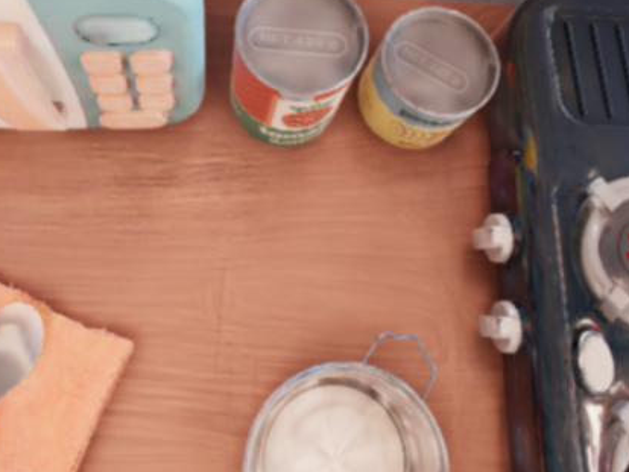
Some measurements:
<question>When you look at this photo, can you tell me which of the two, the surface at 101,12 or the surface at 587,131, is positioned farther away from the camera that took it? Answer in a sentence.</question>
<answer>My answer is the surface at 587,131.</answer>
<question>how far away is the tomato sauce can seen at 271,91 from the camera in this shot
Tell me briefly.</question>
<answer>292 millimeters, roughly.</answer>
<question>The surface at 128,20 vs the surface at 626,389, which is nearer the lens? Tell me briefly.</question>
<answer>The surface at 128,20, it seems.</answer>
